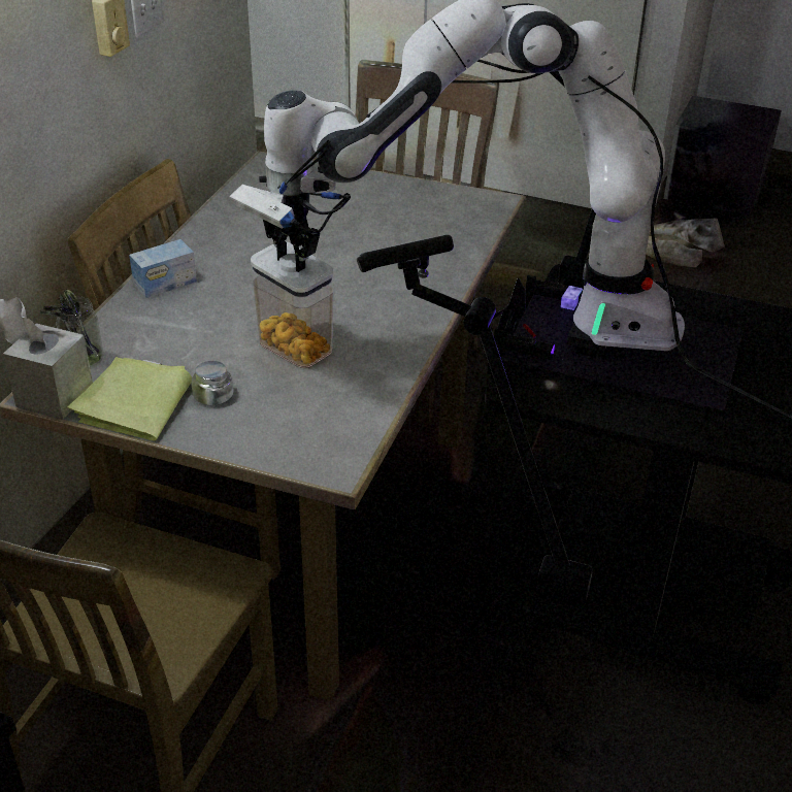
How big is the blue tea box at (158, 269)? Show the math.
Real span ~ 14.4 cm
Edge pixels: (133, 277), (194, 258)
Apparent span = sqrt((194 - 133)**2 + (277 - 258)**2) = 64 px
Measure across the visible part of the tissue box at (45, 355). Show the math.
Real span ~ 15.4 cm
Edge pixels: (6, 366), (85, 344)
Apparent span = sqrt((85 - 6)**2 + (366 - 344)**2) = 82 px
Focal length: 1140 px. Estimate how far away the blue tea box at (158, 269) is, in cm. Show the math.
Depth = focal length * real span / apparent span = 1140 * 14.4 / 64 = 256.5 cm
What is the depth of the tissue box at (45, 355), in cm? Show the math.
Depth = focal length * real span / apparent span = 1140 * 15.4 / 82 = 214.1 cm
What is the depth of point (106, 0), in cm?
251.8
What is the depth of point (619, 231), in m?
2.21
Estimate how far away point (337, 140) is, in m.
2.00
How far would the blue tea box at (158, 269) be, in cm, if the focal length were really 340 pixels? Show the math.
Depth = focal length * real span / apparent span = 340 * 14.4 / 64 = 76.5 cm
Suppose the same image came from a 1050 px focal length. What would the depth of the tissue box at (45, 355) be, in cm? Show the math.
Depth = focal length * real span / apparent span = 1050 * 15.4 / 82 = 197.2 cm
